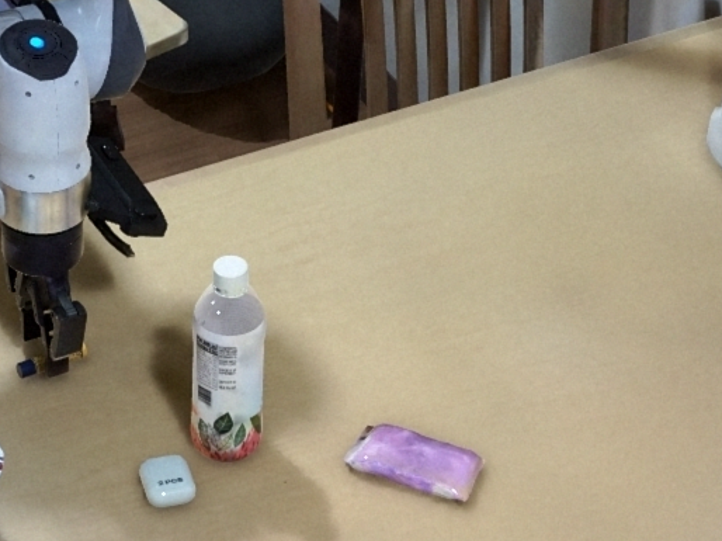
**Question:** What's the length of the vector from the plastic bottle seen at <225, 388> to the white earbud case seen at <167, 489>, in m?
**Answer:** 0.10 m

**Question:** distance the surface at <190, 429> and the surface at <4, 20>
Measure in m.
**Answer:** 0.42 m

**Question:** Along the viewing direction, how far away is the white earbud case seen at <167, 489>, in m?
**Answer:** 2.13 m

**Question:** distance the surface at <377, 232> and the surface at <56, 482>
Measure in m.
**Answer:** 0.48 m

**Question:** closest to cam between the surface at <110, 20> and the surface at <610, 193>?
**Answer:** The surface at <110, 20>

